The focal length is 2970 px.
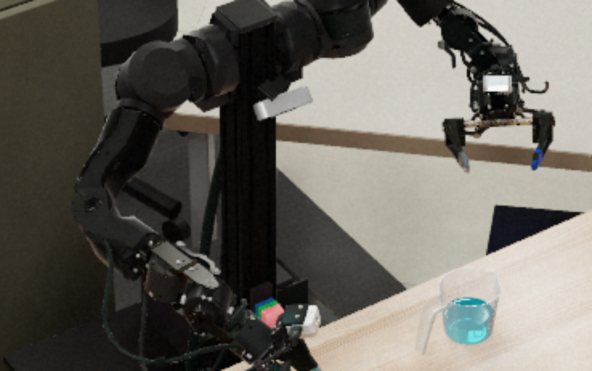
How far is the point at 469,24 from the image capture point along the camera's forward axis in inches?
175.54

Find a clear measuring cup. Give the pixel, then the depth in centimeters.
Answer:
(470, 293), 445.6 centimeters

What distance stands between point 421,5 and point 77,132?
0.68 meters

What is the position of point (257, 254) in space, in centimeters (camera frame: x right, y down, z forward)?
(-5.7, 10.2, 439.9)

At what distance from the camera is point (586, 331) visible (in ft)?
14.60

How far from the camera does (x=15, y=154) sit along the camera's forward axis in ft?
15.64

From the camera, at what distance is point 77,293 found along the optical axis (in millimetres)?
5003

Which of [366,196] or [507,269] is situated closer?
[507,269]

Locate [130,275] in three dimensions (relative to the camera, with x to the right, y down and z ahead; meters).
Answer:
(-0.223, 0.121, 4.010)

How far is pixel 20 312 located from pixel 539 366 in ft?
3.28

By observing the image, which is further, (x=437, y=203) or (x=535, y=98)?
(x=437, y=203)

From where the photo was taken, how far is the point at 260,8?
4.18m

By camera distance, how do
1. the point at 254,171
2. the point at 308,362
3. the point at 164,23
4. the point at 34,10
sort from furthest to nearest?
the point at 164,23 → the point at 34,10 → the point at 254,171 → the point at 308,362

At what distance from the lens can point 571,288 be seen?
453.3 centimetres

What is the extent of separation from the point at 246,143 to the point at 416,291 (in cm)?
42.9

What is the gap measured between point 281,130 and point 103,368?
513 millimetres

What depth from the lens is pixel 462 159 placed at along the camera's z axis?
436.7 cm

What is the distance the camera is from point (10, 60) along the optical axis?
15.294 ft
